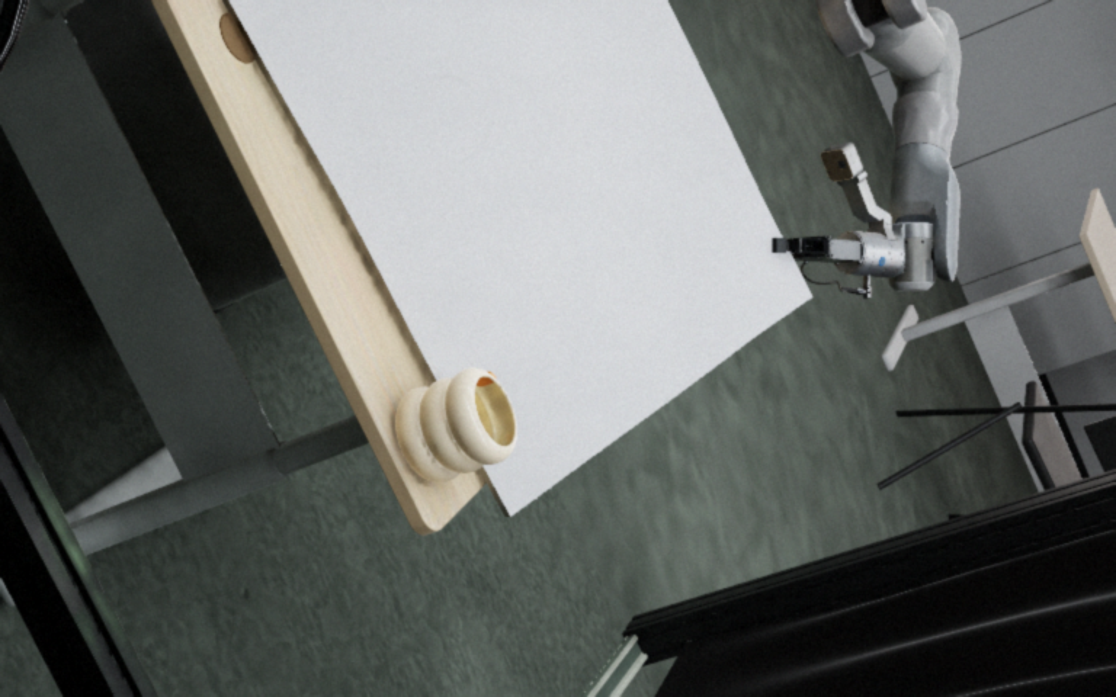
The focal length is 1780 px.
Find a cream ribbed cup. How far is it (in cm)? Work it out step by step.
Location: (465, 407)
Edge pixels: (438, 380), (474, 471)
Size in the image = sqrt((474 - 438)^2 + (471 - 380)^2) = 98 px
Physical size: about 10.2 cm
Distance from the camera = focal length * physical size / size in the image = 1780 * 10.2 / 98 = 185.3 cm
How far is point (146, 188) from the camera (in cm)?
201.7
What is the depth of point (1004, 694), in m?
2.695
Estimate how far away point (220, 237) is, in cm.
243.8
